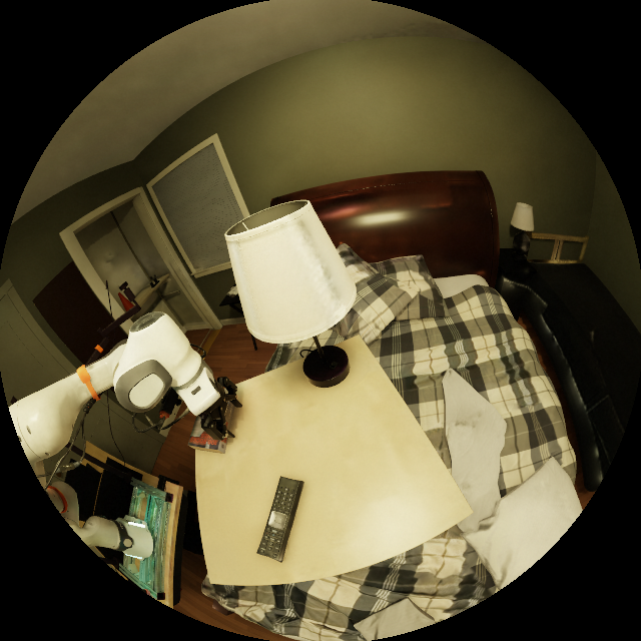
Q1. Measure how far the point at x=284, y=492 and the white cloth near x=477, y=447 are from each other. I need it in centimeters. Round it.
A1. 71 cm

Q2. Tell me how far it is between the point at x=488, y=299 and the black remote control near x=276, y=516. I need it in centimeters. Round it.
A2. 133 cm

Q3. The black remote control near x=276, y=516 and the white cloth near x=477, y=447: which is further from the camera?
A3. the white cloth

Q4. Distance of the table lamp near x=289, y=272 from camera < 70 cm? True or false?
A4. true

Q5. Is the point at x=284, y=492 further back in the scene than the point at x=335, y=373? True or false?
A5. false

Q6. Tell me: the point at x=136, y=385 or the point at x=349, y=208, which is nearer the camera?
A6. the point at x=136, y=385

